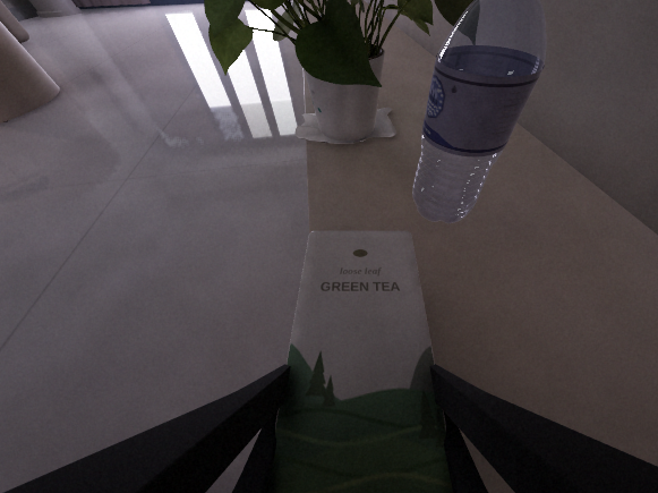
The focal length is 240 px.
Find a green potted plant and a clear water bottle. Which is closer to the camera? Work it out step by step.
Green potted plant: pixel (340, 36), depth: about 18.1 cm
Clear water bottle: pixel (481, 42), depth: about 13.6 cm
Compare the depths: 13.6 < 18.1
Closer: clear water bottle
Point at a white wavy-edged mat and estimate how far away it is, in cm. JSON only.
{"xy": [383, 119], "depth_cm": 39.2}
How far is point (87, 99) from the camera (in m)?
1.199
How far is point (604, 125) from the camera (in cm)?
27.1
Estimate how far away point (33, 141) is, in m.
0.938
